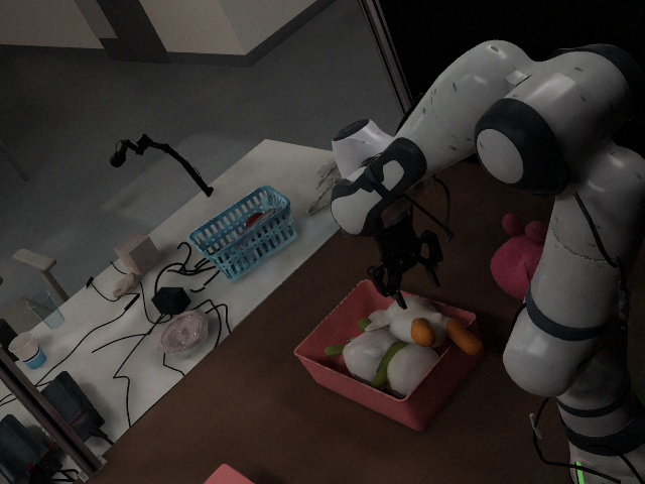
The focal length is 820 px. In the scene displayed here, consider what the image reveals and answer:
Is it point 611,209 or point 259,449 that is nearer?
point 611,209

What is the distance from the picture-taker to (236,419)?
1774 millimetres

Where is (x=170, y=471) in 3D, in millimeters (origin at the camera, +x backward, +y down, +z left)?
(-1729, 485, 321)

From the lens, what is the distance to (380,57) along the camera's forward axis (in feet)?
7.178

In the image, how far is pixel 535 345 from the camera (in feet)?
3.457

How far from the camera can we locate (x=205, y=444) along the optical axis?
5.752 ft

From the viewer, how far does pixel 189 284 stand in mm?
2293

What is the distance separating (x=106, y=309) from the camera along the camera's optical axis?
7.771ft

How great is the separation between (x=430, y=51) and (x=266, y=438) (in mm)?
1017

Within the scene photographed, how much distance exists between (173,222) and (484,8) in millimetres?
1240

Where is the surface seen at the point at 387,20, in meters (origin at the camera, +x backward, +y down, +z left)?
(-2.080, -0.562, -0.165)

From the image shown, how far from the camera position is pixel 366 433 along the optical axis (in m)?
1.599

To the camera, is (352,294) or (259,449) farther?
(352,294)

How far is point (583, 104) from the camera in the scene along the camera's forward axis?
0.884 m

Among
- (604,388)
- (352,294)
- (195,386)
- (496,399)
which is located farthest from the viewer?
(195,386)

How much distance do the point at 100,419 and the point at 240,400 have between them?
0.377 m

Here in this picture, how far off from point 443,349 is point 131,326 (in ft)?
3.127
